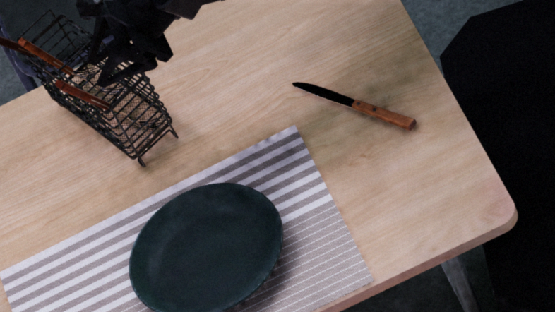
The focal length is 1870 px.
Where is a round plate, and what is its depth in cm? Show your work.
Position in the image: (207, 272)
Edges: (137, 297), (274, 205)
Apparent size = sqrt((274 - 137)^2 + (297 - 205)^2) = 165 px
Physical size: about 21.3 cm
Distance from the camera = focal length * physical size / apparent size = 1870 * 21.3 / 165 = 241.4 cm
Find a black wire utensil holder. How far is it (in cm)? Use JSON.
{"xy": [64, 102], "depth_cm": 262.6}
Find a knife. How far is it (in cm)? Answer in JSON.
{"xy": [397, 122], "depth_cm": 245.1}
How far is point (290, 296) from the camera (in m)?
2.372
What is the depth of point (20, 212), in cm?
261.7
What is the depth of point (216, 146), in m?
2.555
